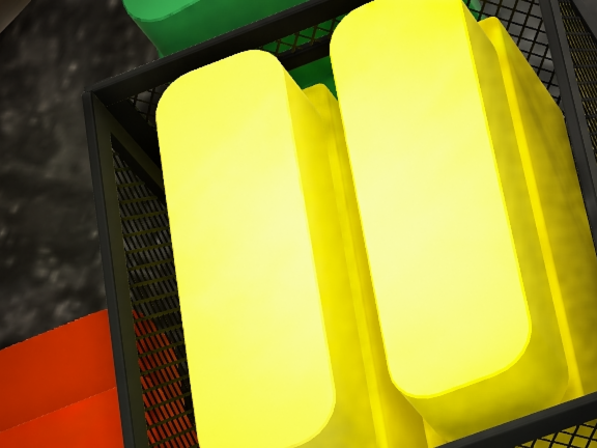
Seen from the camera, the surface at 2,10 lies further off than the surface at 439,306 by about 4.5 in.
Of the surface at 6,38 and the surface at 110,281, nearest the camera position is the surface at 110,281.
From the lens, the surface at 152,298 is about 24.7 in away.
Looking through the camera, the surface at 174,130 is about 24.3 in away.
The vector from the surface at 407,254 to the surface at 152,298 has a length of 2.8 in.
